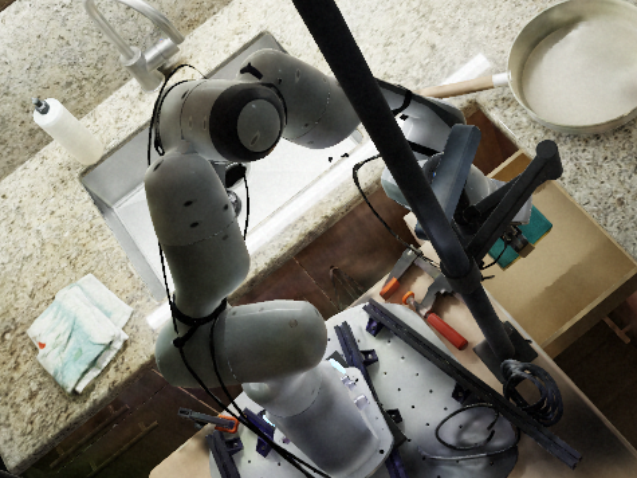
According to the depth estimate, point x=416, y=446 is 1.68 m from the camera.
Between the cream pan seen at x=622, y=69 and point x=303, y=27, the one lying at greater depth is point x=303, y=27.
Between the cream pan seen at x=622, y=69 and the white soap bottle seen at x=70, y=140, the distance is 1.11 m.
